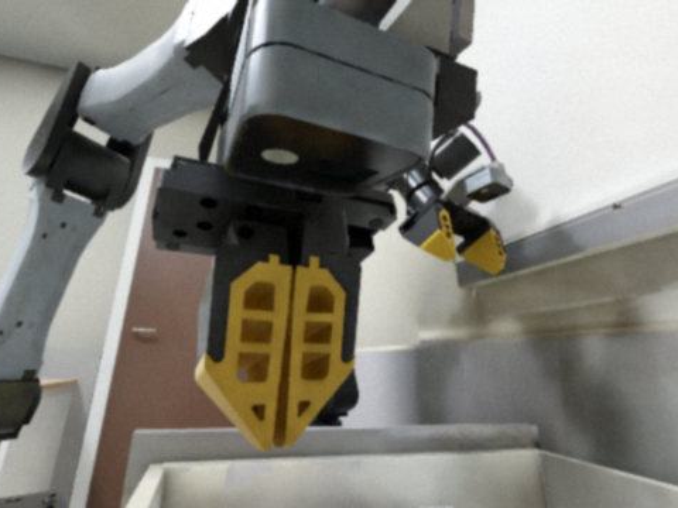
Prompt: In the actual world, the spot at (x=360, y=78) is how far from the spot at (x=372, y=433)? (in inches)
Response: 16.3 inches

Prompt: So how far away from us is the spot at (x=273, y=330) in this picture? (in inches)
Response: 4.1 inches

Prompt: What's the distance to the spot at (x=372, y=433) from the camera position? (in inches)
Response: 15.4 inches

Prompt: Of the spot at (x=348, y=141) and the spot at (x=637, y=52), which is a longer way from the camera?
Response: the spot at (x=637, y=52)

Prompt: the camera and the spot at (x=134, y=161) more than 20 inches apart?
Response: no

Prompt: Please compare the spot at (x=181, y=435) and the spot at (x=360, y=78) and say which is nearer to the camera.
Response: the spot at (x=360, y=78)

Prompt: Estimate the true distance between the spot at (x=637, y=52) and the spot at (x=348, y=141). (in inches)
Response: 20.9 inches

